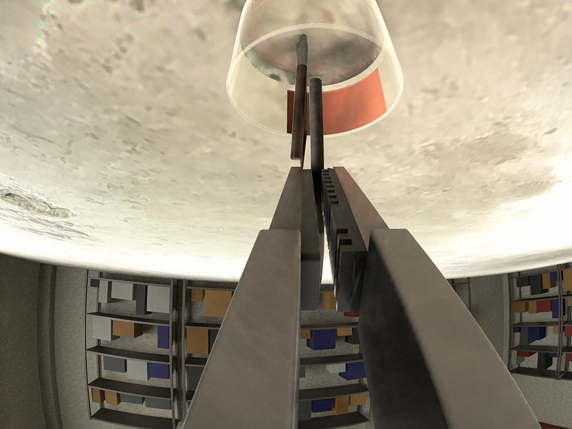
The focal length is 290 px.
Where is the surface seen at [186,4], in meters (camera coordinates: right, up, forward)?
(-0.045, 0.095, 0.102)

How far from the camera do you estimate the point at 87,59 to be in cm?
12.4

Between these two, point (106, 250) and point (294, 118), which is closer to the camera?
point (294, 118)

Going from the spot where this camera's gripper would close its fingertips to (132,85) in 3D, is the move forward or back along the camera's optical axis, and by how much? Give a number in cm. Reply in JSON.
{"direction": "forward", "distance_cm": 5.9}

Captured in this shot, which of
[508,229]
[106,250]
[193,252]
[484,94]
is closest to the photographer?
[484,94]

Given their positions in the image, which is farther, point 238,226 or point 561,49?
point 238,226

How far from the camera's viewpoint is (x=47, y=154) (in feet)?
0.746

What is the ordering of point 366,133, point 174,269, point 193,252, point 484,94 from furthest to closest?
1. point 174,269
2. point 193,252
3. point 366,133
4. point 484,94

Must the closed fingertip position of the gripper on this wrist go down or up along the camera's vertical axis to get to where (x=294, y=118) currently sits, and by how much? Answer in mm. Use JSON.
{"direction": "up", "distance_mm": 27}

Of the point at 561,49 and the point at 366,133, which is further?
the point at 366,133

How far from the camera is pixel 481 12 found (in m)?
0.092

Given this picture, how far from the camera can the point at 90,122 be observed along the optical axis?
187mm

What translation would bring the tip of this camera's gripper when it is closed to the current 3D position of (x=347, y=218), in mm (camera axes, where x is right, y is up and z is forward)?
(1, -10, -41)

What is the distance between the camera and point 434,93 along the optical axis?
0.159 metres

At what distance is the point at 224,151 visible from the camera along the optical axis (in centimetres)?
24.7

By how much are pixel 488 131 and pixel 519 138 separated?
0.041 meters

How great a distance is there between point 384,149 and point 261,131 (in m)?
0.107

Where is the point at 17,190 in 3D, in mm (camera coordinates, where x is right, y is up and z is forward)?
(-460, 42, 345)

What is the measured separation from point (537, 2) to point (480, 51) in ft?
0.155

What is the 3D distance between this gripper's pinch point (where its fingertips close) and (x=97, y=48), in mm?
143

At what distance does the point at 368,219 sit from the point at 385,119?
0.167 metres

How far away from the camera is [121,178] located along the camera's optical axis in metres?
0.299

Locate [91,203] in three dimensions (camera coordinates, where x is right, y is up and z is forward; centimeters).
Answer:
(-31.2, 1.7, 39.4)

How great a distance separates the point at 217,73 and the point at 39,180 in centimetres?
32.7

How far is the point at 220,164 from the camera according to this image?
272 mm

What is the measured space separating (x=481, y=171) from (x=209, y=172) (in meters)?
0.295

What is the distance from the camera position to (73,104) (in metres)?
0.161
